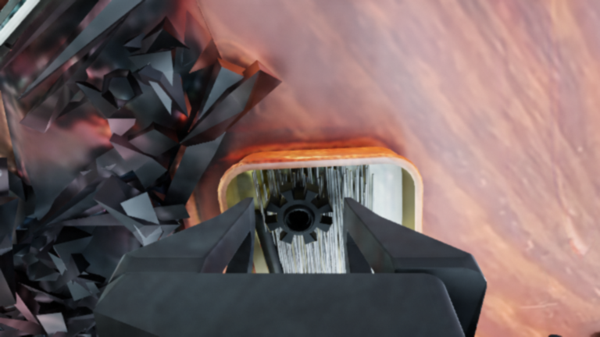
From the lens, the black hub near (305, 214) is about 18 cm away.
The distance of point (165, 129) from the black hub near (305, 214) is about 6 cm.
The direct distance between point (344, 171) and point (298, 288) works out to 9 cm.
